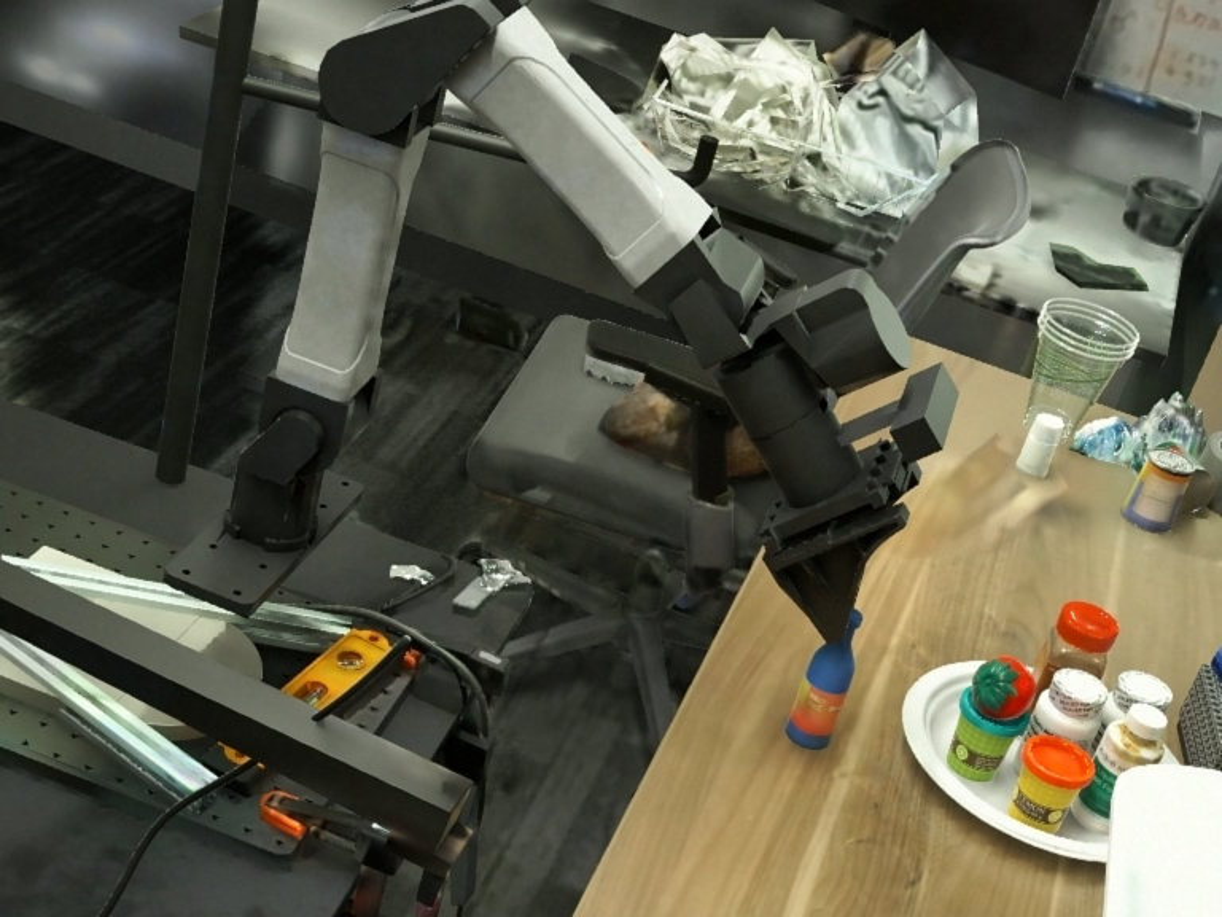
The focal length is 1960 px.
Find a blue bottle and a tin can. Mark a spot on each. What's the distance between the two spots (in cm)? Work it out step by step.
Blue bottle: pixel (817, 693), depth ≈ 136.6 cm
Tin can: pixel (1167, 473), depth ≈ 177.4 cm
Difference in the image plane ≈ 38.9 cm
Depth difference = 177.4 - 136.6 = 40.8 cm
Total distance = √(difference in the image plane² + depth difference²) = √(38.9² + 40.8²) = 56.4 cm
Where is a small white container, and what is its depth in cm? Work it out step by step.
Position in the image: (1041, 441)
Edges: (1028, 475), (1053, 415)
Apparent span = √((1053 - 1028)² + (475 - 415)²) = 65 px
Physical span ≈ 6.1 cm
Distance = focal length · physical span / apparent span = 1960 · 6.1 / 65 = 183.9 cm
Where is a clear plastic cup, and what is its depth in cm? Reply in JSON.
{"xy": [1065, 371], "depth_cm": 186.0}
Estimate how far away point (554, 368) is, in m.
2.986
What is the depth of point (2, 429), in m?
1.792
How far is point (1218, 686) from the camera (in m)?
1.479
